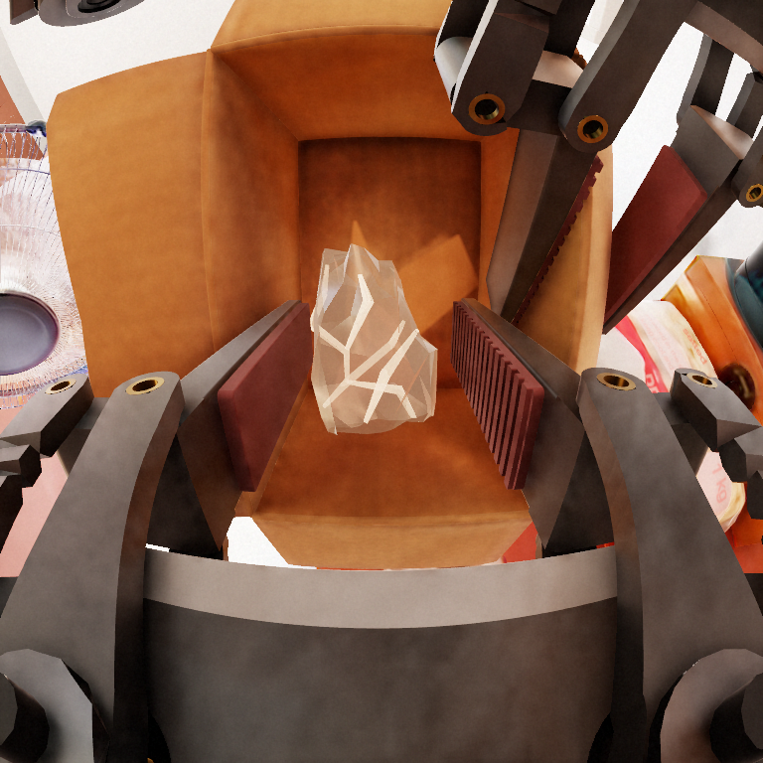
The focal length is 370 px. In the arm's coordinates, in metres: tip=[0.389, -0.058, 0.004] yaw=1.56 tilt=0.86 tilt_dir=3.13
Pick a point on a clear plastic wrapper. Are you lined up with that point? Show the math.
Clear plastic wrapper: at (360, 311)
Where the gripper would land if lowered vertically: (382, 366)
Offset right in the image: about -0.008 m
Offset up in the image: about 0.021 m
Image right, in the arm's axes = (cos(yaw), sin(yaw)) = (cos(1.56), sin(1.56)) = (0.011, 1.000)
Image up, in the arm's axes = (-sin(yaw), cos(yaw)) = (-1.000, 0.011)
Move = offset right * image right + offset up * image up = -0.008 * (0.011, 1.000) + 0.021 * (-1.000, 0.011) = (-0.021, -0.008) m
New position = tip + move = (0.389, -0.058) + (-0.021, -0.008) = (0.368, -0.066) m
Length of the move = sqrt((-0.021)^2 + (-0.008)^2) = 0.022 m
Lined up (within 0.02 m)? 0.022 >= 0.02, so no
